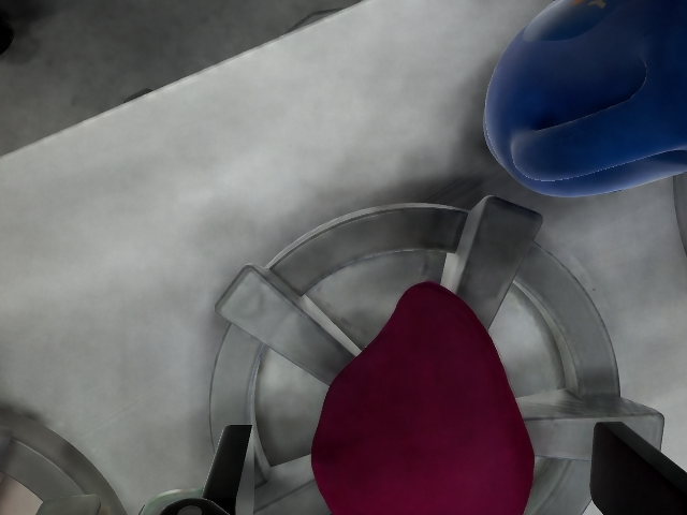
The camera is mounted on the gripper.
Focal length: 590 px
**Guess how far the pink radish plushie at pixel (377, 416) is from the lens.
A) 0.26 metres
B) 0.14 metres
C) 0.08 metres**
B) 0.14 metres

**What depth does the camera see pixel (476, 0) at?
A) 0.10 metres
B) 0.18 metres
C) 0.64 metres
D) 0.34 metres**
B) 0.18 metres

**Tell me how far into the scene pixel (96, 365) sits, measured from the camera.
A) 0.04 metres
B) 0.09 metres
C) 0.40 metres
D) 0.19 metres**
D) 0.19 metres

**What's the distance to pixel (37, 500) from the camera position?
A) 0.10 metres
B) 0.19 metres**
B) 0.19 metres

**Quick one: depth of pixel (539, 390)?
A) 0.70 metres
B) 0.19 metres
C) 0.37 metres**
B) 0.19 metres

